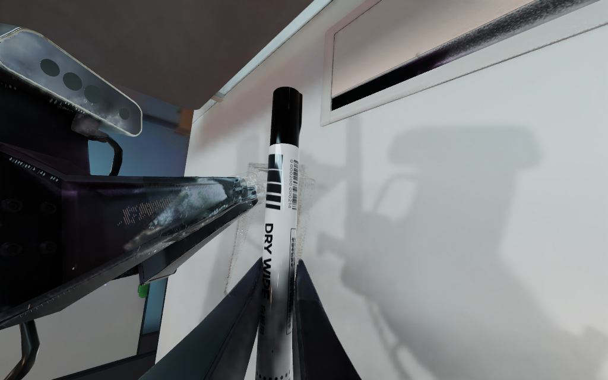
sensor-to-whiteboard marker located at (284, 222) distance (cm) = 9.8
the point at (3, 150) depth from viewpoint (cm) = 7.4
depth at the point at (210, 329) (cm) = 6.4
the point at (56, 76) depth (from camera) (cm) = 10.7
lens-to-point at (267, 295) distance (cm) = 9.3
the point at (157, 276) camera distance (cm) = 12.5
